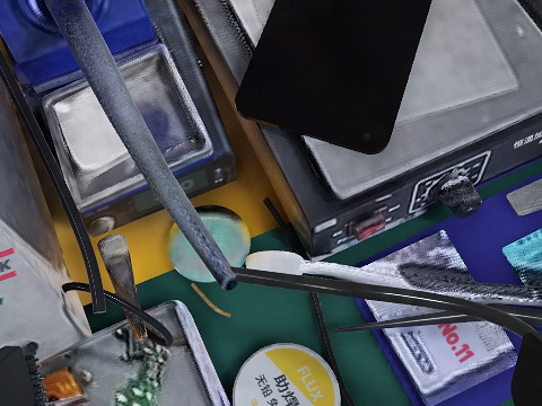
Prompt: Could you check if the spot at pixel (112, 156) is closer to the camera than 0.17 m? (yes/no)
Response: no

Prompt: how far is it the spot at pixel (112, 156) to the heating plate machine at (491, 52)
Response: approximately 0.189 m

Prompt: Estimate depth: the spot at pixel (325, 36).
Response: approximately 0.306 m

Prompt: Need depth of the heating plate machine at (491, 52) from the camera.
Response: approximately 0.305 m

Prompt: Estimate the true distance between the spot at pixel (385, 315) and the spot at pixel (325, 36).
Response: approximately 0.139 m

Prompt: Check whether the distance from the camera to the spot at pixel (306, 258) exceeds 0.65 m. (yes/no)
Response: no

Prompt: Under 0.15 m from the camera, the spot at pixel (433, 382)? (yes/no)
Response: no

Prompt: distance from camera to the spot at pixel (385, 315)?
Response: approximately 0.299 m

